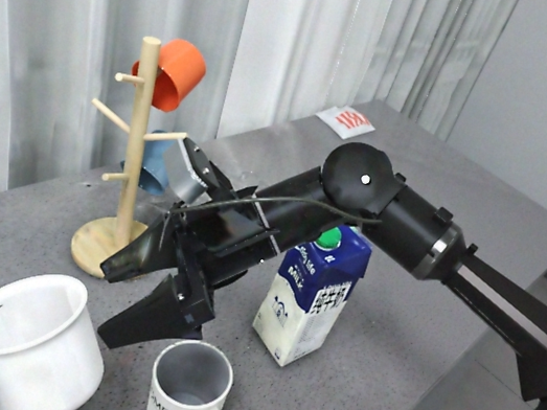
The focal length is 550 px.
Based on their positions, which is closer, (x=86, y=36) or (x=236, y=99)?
(x=86, y=36)

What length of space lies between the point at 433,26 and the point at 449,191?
1.870ft

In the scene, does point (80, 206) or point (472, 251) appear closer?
point (472, 251)

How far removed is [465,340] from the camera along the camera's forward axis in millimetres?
864

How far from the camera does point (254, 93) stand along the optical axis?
1.227 meters

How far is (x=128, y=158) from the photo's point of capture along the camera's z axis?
0.732 m

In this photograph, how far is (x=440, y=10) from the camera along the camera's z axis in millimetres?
1507

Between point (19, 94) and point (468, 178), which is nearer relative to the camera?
point (19, 94)

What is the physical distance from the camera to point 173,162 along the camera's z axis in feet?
1.409

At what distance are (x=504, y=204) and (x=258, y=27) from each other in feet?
2.230

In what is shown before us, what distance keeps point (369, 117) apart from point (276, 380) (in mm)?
877

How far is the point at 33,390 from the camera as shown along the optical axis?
0.442 metres

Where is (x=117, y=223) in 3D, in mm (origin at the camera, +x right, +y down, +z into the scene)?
(-218, 26, 793)

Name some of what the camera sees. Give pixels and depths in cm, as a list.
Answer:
- blue white milk carton (303, 319): 68.2 cm
- cream white mug (184, 392): 66.8 cm
- flat white packet (345, 121): 133.3 cm
- wooden mug tree (90, 241): 81.4 cm
- white cup (20, 324): 50.6 cm

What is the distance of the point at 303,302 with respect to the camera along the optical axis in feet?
2.193

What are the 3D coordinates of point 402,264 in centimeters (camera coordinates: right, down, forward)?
(10.6, 4.9, 44.8)

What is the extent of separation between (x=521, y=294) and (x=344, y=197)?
16.0 centimetres

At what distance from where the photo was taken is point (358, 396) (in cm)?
73.1
